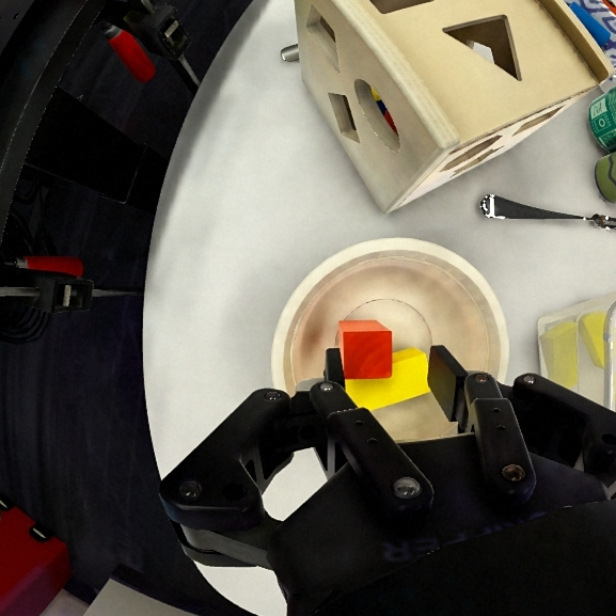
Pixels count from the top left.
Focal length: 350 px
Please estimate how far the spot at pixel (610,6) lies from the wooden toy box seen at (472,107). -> 476 millimetres
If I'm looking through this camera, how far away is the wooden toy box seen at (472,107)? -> 127 millimetres
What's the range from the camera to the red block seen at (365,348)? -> 200 millimetres
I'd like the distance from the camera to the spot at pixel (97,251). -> 1042 millimetres
